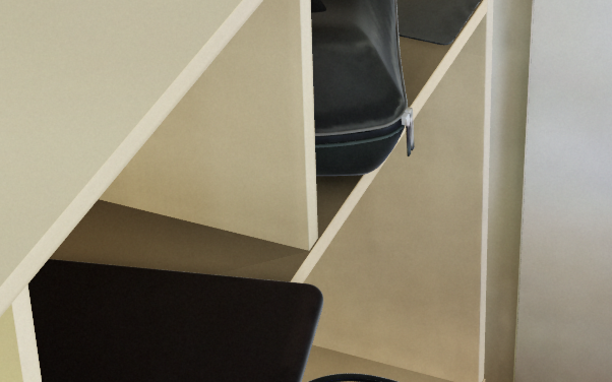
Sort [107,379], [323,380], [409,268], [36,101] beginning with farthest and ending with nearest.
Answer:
[409,268], [323,380], [107,379], [36,101]

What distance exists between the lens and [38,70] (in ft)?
4.214

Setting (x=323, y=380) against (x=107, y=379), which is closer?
(x=107, y=379)

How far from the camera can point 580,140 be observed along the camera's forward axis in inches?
93.41

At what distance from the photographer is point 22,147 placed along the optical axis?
1219 mm

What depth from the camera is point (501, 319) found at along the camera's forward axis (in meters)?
2.653

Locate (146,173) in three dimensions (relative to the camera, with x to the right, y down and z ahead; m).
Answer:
(-0.122, -0.014, 1.601)

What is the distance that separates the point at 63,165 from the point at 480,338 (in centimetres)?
97.6

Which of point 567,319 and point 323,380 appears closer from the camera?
point 323,380

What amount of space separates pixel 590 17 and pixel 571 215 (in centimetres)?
27.3

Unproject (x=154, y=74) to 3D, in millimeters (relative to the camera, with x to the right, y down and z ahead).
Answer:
(-93, -71, 1277)

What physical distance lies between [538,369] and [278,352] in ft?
3.862

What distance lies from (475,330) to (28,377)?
38.91 inches

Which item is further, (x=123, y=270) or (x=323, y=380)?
(x=323, y=380)

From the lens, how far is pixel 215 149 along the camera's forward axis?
5.113 ft

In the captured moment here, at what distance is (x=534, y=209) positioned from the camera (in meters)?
2.456

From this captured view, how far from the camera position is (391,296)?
2124 millimetres

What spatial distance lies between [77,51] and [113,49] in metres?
0.022

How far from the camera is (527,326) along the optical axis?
256.4 cm

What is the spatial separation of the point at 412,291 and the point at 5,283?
102.7 cm

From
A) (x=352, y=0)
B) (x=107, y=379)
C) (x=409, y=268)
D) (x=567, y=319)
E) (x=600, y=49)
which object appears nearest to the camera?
(x=107, y=379)

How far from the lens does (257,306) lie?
1.506 meters

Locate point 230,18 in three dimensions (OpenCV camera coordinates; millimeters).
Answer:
(-48, -110, 1329)
